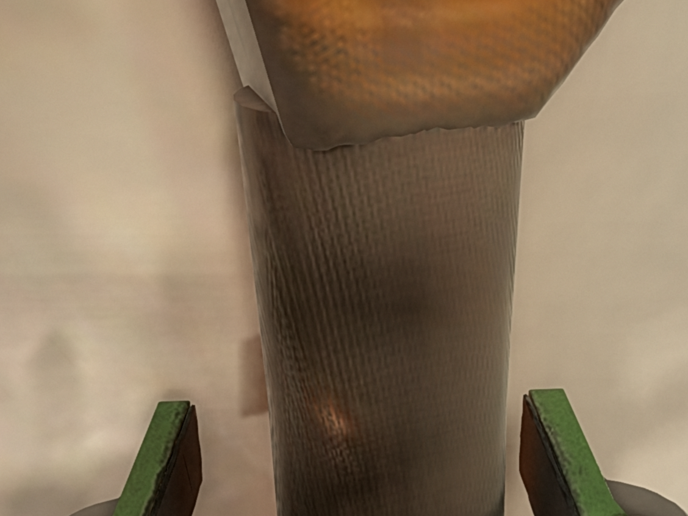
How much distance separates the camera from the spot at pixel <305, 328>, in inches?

4.2 in

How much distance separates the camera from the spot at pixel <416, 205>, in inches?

3.7 in

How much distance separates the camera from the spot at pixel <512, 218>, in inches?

4.2 in

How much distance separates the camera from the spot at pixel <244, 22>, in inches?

3.7 in

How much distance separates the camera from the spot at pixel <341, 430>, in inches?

4.4 in

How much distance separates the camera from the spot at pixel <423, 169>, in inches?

3.6 in

